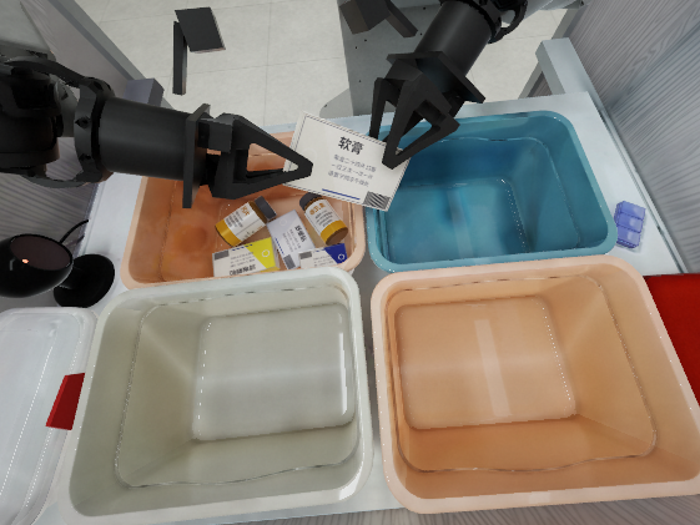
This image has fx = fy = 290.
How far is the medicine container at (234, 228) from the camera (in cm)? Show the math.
Actual span: about 8.2 cm
Edges: (221, 238), (260, 210)
Apparent span = sqrt((260 - 221)^2 + (238 - 210)^2) = 48 px
Depth = focal length * actual span / apparent span = 290 * 8.2 / 48 = 49.5 cm
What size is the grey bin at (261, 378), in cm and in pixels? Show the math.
Actual span: about 32.0 cm
Edges: (76, 413), (367, 380)
Apparent span = sqrt((367 - 76)^2 + (413 - 380)^2) = 293 px
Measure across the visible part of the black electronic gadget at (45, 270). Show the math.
Actual span: about 9.0 cm
Edges: (42, 293), (50, 238)
Apparent span = sqrt((50 - 42)^2 + (293 - 238)^2) = 56 px
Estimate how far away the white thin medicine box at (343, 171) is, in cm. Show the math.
Actual span: about 7.1 cm
Edges: (336, 197), (356, 131)
Apparent span = sqrt((356 - 336)^2 + (197 - 131)^2) = 69 px
Depth = focal length * actual span / apparent span = 290 * 7.1 / 69 = 29.8 cm
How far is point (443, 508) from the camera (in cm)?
27.3
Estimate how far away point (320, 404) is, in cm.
45.5
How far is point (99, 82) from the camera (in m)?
0.20
